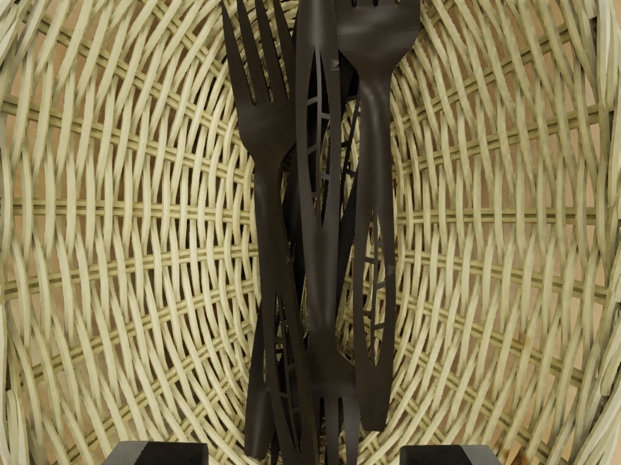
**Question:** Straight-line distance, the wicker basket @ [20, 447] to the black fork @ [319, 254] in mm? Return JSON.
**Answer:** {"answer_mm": 91}

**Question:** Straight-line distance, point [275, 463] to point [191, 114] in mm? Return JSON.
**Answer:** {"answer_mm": 120}

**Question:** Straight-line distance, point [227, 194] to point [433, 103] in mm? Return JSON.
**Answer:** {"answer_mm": 74}

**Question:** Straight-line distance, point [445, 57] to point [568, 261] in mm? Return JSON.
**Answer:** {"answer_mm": 71}

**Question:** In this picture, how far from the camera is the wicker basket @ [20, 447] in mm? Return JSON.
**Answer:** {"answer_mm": 116}

